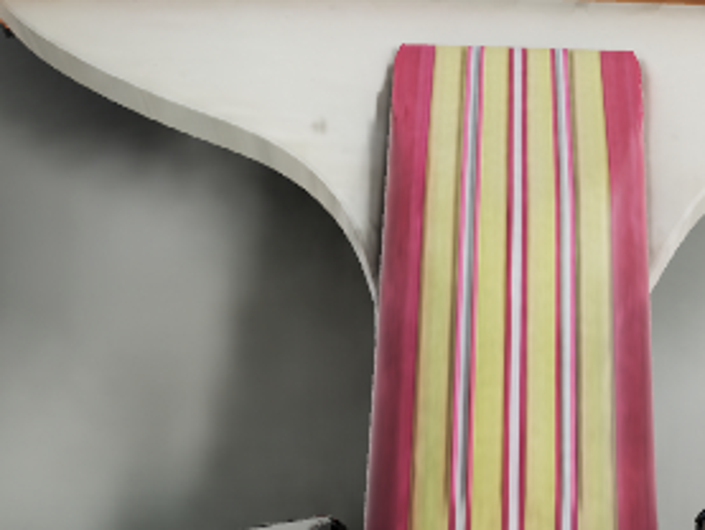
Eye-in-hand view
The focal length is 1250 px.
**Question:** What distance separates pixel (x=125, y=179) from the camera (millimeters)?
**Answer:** 159 mm.

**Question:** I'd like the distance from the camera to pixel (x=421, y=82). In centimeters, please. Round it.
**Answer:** Maybe 12 cm.

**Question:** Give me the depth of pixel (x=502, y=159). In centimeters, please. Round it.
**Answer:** 11 cm.

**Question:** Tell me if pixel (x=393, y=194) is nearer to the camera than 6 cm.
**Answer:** No

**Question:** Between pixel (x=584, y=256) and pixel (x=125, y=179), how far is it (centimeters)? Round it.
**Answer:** Roughly 7 cm.

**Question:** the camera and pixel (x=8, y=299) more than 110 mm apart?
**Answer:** Yes

